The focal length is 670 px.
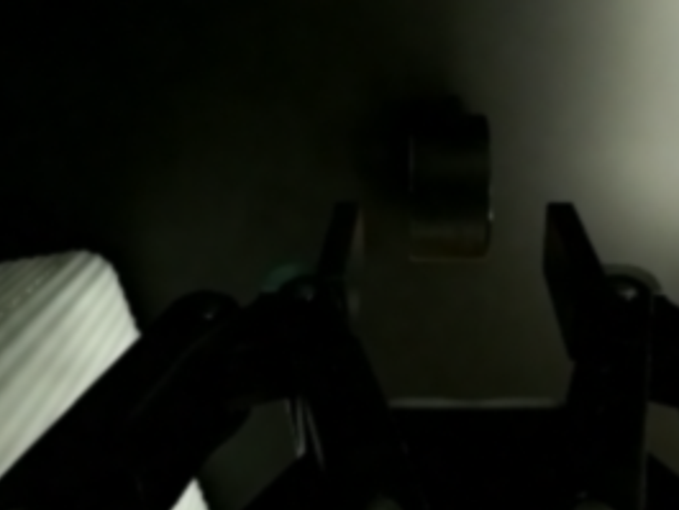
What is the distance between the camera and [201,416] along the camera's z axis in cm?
14.7

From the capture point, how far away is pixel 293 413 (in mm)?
145

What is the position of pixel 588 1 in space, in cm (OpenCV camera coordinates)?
(8.4, -8.5, 20.4)

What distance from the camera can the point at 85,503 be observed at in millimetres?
104

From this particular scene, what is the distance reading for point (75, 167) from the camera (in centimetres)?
25.9

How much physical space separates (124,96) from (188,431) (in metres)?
0.142

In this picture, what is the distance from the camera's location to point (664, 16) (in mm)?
203

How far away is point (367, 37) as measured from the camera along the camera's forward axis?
22.0 cm

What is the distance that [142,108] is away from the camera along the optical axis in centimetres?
24.4

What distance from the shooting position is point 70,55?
0.237 m

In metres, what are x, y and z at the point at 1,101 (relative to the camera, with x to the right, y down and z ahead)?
(-0.118, -0.058, 0.249)
